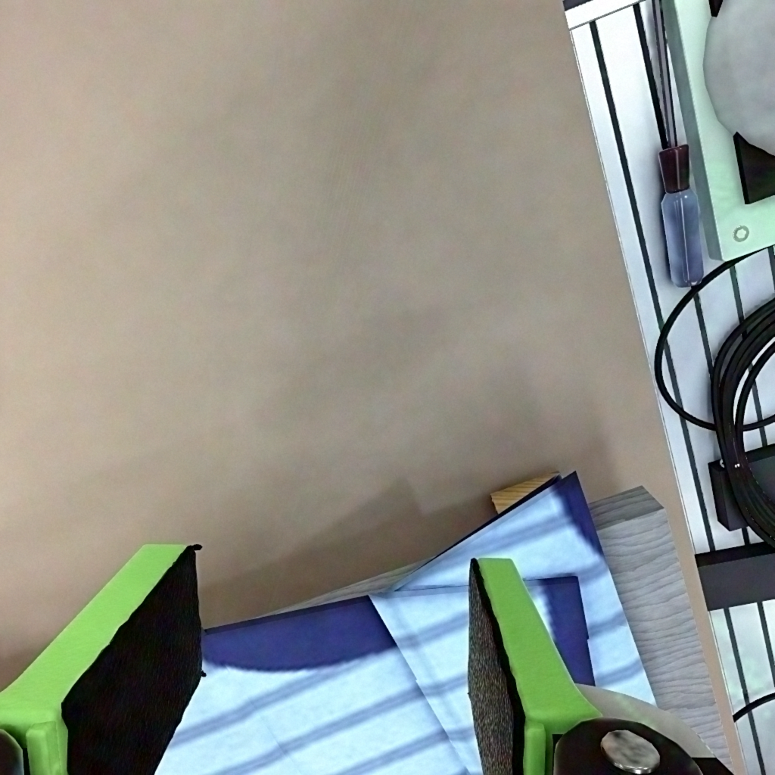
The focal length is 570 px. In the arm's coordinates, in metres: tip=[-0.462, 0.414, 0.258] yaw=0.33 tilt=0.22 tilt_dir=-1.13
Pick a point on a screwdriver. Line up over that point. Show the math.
Screwdriver: pixel (680, 234)
Spot straight below the gripper: (361, 346)
Gap right in the picture ≈ 0.223 m
Gap up in the picture ≈ 0.052 m
Picture right, in the arm's axes = (cos(yaw), sin(yaw)) = (cos(0.33), sin(0.33)) = (0.946, 0.324)
Picture up, in the arm's axes = (-sin(yaw), cos(yaw)) = (-0.324, 0.946)
Move = gap right × picture right + gap up × picture up = 0.223 × (0.946, 0.324) + 0.052 × (-0.324, 0.946) = (0.194, 0.121) m
Goal = tip + move = (-0.462, 0.414) + (0.194, 0.121) = (-0.268, 0.535) m
Length of the move = √(0.194² + 0.121²) = 0.229 m
Already lined up (within 0.02 m)? 0.229 ≥ 0.02, so no
